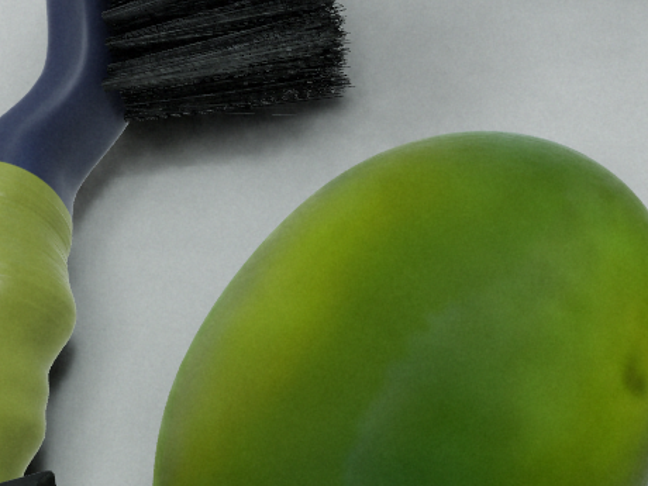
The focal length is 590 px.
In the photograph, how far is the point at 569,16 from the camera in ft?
0.651

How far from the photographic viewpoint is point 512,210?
0.206 ft

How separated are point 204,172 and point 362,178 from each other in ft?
0.316

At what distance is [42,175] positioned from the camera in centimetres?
12.9

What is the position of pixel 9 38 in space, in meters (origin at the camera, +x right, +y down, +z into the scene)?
(-0.101, -0.066, 0.210)

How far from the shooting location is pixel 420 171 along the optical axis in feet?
0.230

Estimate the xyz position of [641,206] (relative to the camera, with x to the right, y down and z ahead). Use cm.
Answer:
(4.1, -0.5, 7.2)

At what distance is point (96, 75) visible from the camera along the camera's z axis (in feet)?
0.476

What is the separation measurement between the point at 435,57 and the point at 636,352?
0.148 m

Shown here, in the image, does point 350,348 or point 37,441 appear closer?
point 350,348

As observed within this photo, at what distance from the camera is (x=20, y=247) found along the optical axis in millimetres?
114

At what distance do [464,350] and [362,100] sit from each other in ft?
0.438

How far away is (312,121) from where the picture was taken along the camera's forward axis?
0.568 feet

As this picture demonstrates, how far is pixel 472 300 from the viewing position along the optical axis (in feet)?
0.187

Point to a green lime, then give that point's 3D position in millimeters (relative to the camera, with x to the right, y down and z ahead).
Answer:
[397,458], at (7, 20, 52)

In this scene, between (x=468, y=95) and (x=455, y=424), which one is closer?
(x=455, y=424)
